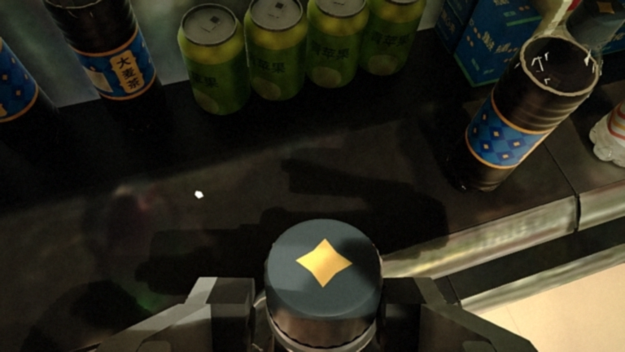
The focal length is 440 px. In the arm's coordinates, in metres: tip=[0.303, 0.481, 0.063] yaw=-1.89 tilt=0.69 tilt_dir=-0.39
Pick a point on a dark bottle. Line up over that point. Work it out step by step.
Dark bottle: pixel (500, 139)
Where the gripper would land: (308, 320)
Gap right in the image ≈ 0.177 m
Gap up in the image ≈ 0.181 m
Image right, in the arm's axes = (cos(yaw), sin(yaw)) = (cos(-1.89), sin(-1.89)) = (-0.314, -0.949)
Image up, in the arm's axes = (-sin(yaw), cos(yaw)) = (0.949, -0.314)
Move = gap right · image right + gap up · image up = 0.177 · (-0.314, -0.949) + 0.181 · (0.949, -0.314) = (0.116, -0.225) m
Target = tip + move = (0.303, 0.481) + (0.116, -0.225) = (0.419, 0.256) m
Distance to move = √(0.116² + (-0.225)²) = 0.253 m
Already lined up (within 0.02 m)? 0.253 ≥ 0.02, so no
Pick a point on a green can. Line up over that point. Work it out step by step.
Green can: pixel (264, 32)
Where the gripper would land: (308, 320)
Gap right in the image ≈ -0.036 m
Gap up in the image ≈ 0.298 m
Image right, in the arm's axes = (cos(yaw), sin(yaw)) = (cos(-1.89), sin(-1.89)) = (-0.314, -0.949)
Image up, in the arm's axes = (-sin(yaw), cos(yaw)) = (0.949, -0.314)
Move = gap right · image right + gap up · image up = -0.036 · (-0.314, -0.949) + 0.298 · (0.949, -0.314) = (0.294, -0.059) m
Target = tip + move = (0.303, 0.481) + (0.294, -0.059) = (0.597, 0.422) m
Distance to move = √(0.294² + (-0.059)²) = 0.300 m
Already lined up (within 0.02 m)? 0.300 ≥ 0.02, so no
